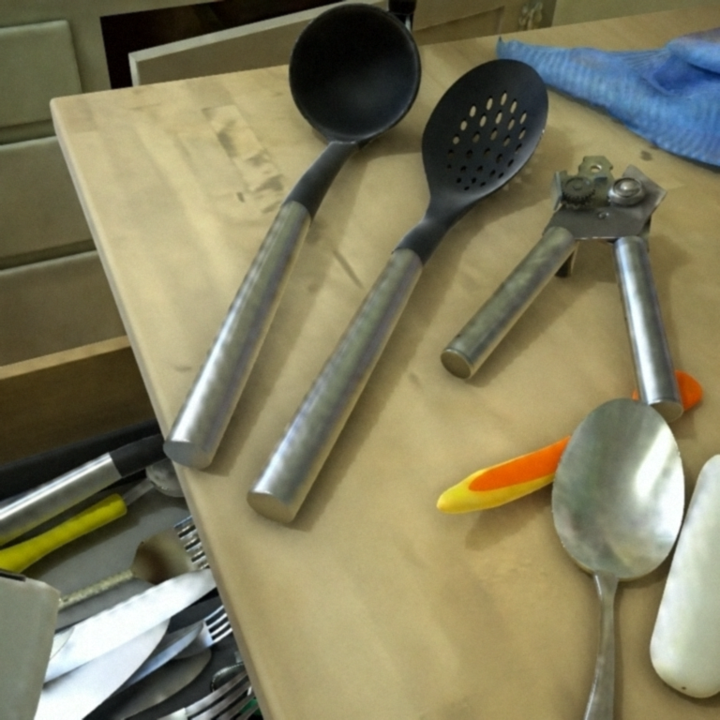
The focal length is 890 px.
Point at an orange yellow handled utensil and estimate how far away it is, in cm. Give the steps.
Pixel: (476, 489)
Opposite edges: (501, 463), (515, 499)
Apparent size = sqrt((515 - 501)^2 + (499 - 463)^2) = 39 px
True size: about 1.6 cm
Depth = focal length * true size / apparent size = 890 * 1.6 / 39 = 36.5 cm
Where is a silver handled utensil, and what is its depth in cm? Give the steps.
Pixel: (72, 487)
Opposite edges: (71, 470), (85, 498)
Apparent size = sqrt((85 - 71)^2 + (498 - 470)^2) = 31 px
True size: about 1.9 cm
Depth = focal length * true size / apparent size = 890 * 1.9 / 31 = 54.5 cm
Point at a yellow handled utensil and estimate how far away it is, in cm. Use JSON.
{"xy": [76, 528], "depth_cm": 54.6}
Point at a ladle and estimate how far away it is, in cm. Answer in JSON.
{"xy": [357, 83], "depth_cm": 58.1}
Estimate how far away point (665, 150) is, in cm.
58.5
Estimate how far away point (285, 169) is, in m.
0.544
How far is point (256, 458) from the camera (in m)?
0.381
